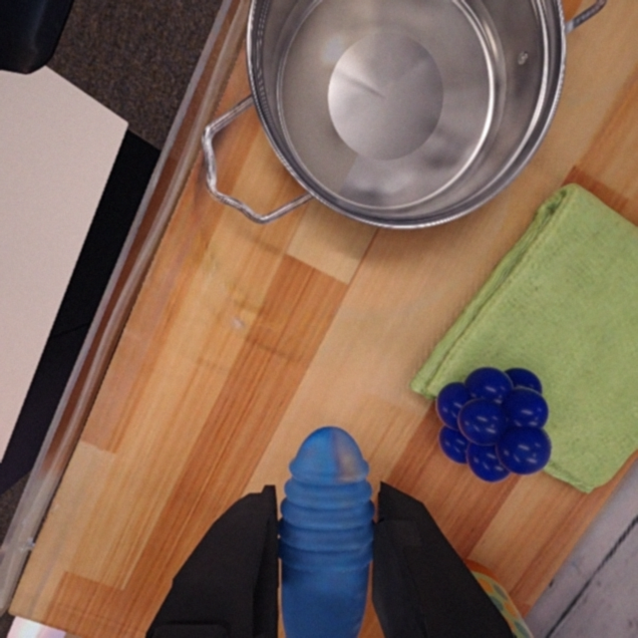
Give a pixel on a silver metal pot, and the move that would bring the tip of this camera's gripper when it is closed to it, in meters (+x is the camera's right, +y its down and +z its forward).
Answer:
[345,106], offset (0.008, -0.135, 0.044)

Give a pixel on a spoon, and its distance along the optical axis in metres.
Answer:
(334,589), 0.088 metres

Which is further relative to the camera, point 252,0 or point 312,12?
point 312,12

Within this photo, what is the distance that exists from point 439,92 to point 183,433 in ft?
0.578

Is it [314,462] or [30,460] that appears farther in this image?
[30,460]

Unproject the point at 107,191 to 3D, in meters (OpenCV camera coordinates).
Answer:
(-0.174, -0.104, 0.300)

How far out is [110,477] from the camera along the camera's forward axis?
16.8cm

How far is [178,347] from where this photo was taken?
15.7 cm

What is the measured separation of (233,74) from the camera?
137mm

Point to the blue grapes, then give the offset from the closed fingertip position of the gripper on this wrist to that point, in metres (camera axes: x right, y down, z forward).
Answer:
(478, 427), offset (0.055, -0.016, 0.035)

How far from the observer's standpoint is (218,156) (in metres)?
0.142

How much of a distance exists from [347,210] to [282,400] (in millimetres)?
88

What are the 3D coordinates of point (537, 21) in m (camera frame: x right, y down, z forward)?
(0.069, -0.094, 0.115)

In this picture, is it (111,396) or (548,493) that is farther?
(548,493)

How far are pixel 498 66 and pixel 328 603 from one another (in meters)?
0.182

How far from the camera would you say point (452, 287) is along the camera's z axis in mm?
157

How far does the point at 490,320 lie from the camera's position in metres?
0.149

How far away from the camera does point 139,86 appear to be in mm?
603

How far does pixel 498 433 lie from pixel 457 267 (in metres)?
0.068

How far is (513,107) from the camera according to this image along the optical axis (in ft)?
0.428
